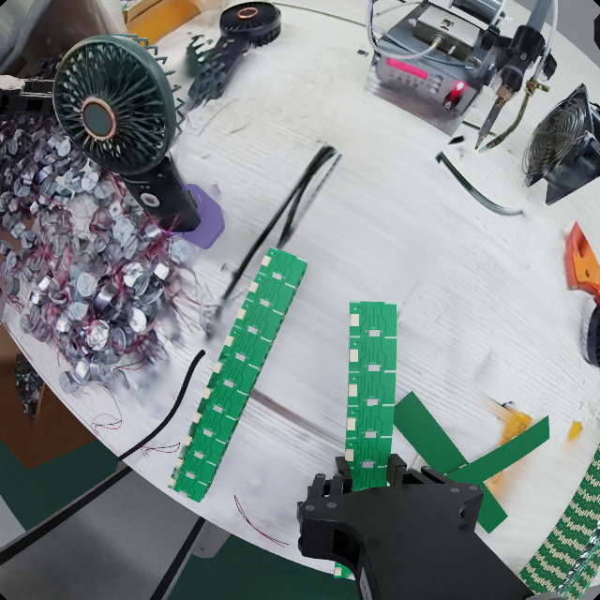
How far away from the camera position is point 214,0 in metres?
0.278

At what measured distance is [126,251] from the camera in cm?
22.9

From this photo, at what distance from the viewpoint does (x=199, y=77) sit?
0.783ft

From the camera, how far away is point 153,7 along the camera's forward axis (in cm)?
21.2

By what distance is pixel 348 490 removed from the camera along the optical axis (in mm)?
135

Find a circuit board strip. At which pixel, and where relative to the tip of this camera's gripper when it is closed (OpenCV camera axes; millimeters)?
[364, 335], offset (-4, -89, 11)

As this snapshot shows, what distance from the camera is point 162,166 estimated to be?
6.19 inches

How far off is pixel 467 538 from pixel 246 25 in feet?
1.630

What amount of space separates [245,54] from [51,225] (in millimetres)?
312

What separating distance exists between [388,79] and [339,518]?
1.189 ft

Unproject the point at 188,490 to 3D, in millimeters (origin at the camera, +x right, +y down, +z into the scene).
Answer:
(-94, 162, 196)

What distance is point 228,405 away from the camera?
0.682ft

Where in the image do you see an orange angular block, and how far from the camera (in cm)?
[585,272], 22.3 cm

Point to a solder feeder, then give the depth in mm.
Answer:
(487, 62), 163 mm

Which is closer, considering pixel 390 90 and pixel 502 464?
pixel 502 464

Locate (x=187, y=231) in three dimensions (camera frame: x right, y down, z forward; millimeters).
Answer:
(-98, -60, 234)

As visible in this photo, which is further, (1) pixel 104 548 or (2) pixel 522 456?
(1) pixel 104 548

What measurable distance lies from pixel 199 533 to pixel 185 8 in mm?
903

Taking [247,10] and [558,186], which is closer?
[558,186]

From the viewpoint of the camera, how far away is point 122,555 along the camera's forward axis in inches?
10.48

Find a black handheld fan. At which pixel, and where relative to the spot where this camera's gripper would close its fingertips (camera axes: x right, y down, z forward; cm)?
(217, 68), offset (-13.7, -37.3, 8.0)

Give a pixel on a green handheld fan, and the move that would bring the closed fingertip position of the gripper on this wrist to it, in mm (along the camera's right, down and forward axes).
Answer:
(98,95), offset (-139, -208, -76)
